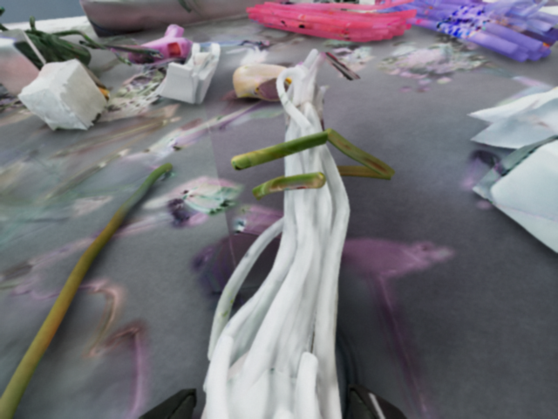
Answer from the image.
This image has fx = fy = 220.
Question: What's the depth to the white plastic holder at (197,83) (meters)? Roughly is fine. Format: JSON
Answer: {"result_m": 0.27}

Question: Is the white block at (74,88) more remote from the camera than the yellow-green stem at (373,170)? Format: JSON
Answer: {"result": true}

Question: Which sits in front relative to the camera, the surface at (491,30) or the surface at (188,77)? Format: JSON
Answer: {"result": "surface at (188,77)"}

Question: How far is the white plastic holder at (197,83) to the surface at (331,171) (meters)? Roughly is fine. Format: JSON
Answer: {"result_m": 0.24}

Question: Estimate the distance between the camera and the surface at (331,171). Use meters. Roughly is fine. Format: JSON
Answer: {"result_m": 0.12}

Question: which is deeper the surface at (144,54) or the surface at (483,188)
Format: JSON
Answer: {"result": "surface at (144,54)"}

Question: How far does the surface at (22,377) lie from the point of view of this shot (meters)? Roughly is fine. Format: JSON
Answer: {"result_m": 0.10}

